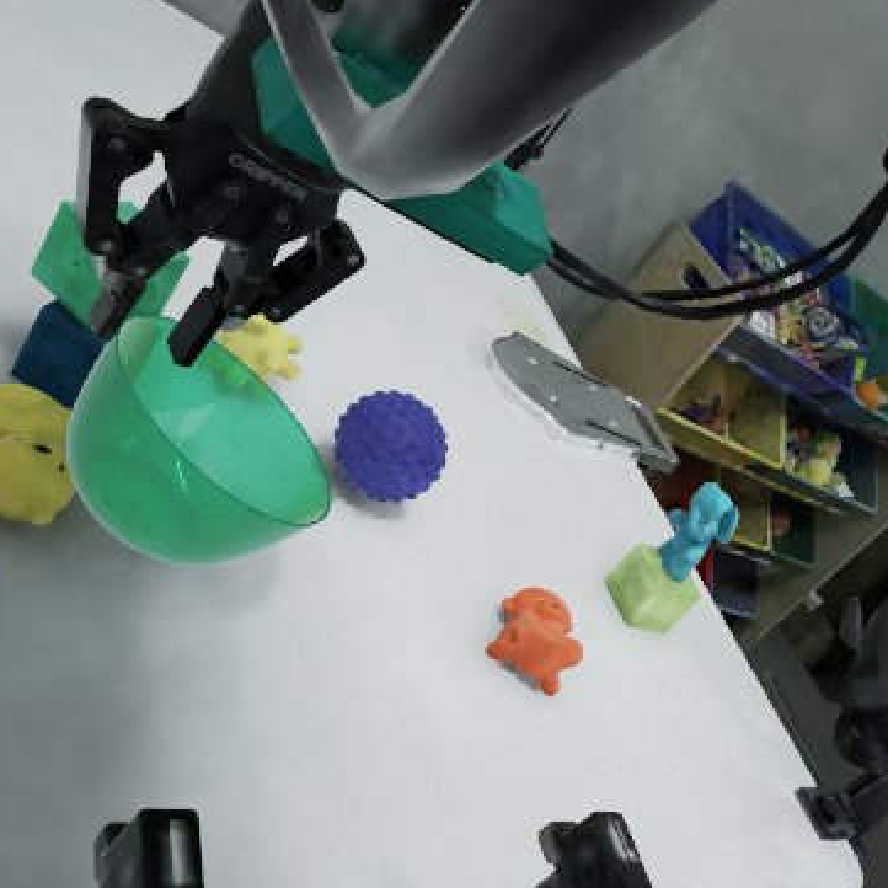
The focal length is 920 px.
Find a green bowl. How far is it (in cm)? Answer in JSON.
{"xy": [242, 483], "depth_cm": 59.0}
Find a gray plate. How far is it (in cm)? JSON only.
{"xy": [596, 404], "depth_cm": 111.4}
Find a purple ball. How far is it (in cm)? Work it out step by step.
Position in the image: (382, 441)
Edges: (365, 396), (415, 496)
Size in the image = sqrt((415 - 365)^2 + (496 - 396)^2) = 112 px
Physical size ≈ 8.2 cm
Distance = focal length * physical size / size in the image = 920 * 8.2 / 112 = 67.4 cm
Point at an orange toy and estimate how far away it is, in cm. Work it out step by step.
Position in the image: (549, 628)
Edges: (509, 617), (578, 662)
Size in the image = sqrt((578 - 509)^2 + (662 - 617)^2) = 82 px
Physical size ≈ 6.1 cm
Distance = focal length * physical size / size in the image = 920 * 6.1 / 82 = 68.4 cm
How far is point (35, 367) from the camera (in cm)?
56.0
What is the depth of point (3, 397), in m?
0.51
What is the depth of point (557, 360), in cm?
113.6
